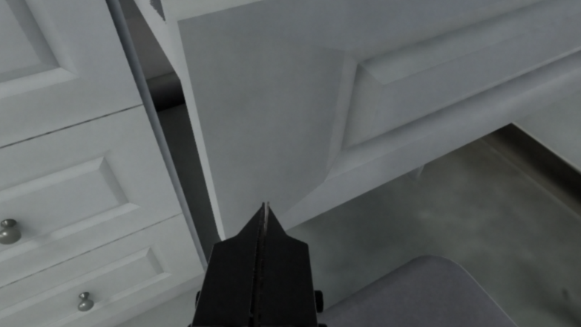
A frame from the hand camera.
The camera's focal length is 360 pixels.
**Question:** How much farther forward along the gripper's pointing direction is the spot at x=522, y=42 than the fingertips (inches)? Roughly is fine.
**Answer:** 3

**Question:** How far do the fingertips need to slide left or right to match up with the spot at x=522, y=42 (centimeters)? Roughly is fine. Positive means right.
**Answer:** 13

